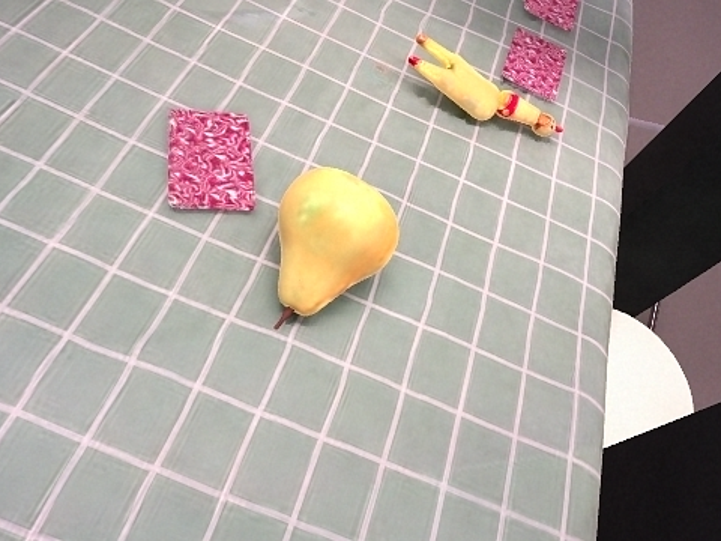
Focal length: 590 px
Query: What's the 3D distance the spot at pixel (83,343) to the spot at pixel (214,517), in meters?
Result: It comes to 0.119m.
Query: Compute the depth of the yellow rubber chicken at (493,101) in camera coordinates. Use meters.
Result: 0.499m or so.
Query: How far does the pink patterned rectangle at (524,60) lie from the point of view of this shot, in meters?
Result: It's 0.572m away.
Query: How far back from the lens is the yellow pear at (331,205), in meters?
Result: 0.340m, roughly.
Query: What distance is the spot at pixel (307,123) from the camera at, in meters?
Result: It's 0.460m away.
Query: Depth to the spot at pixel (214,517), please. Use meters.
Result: The spot at pixel (214,517) sits about 0.305m away.
